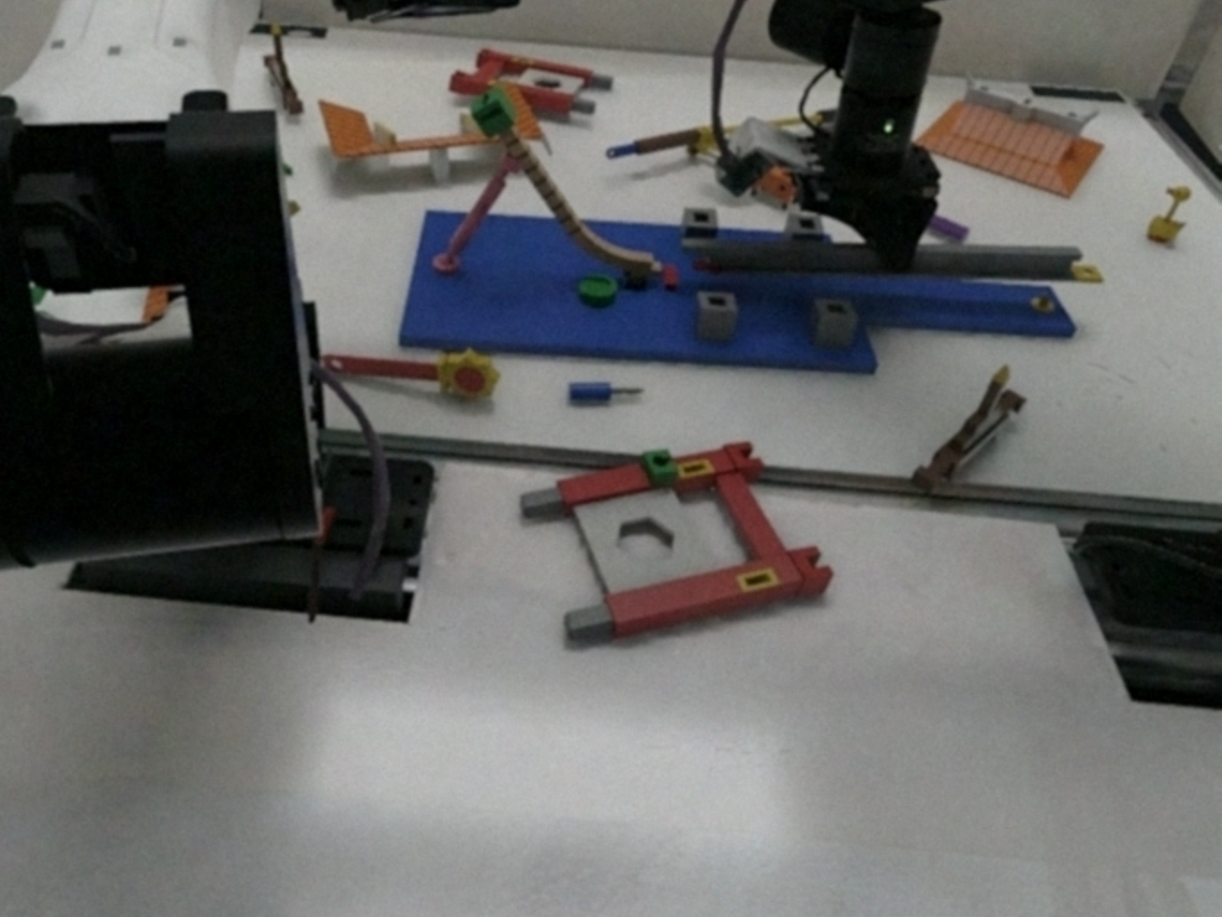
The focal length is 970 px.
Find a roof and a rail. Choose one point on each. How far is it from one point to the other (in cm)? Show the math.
Roof: pixel (1021, 146), depth: about 101.7 cm
Rail: pixel (731, 255), depth: about 79.0 cm
Gap across the image: about 38.0 cm
Depth gap = 101.7 - 79.0 = 22.7 cm
Straight-line distance = sqrt(gap across the image^2 + depth gap^2) = sqrt(38.0^2 + 22.7^2) = 44.3 cm
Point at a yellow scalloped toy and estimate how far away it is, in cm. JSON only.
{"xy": [472, 381], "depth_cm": 69.2}
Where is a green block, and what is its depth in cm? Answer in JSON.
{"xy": [492, 113], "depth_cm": 71.1}
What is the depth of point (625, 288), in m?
0.798
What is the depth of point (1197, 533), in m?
0.606
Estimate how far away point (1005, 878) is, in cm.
46.3
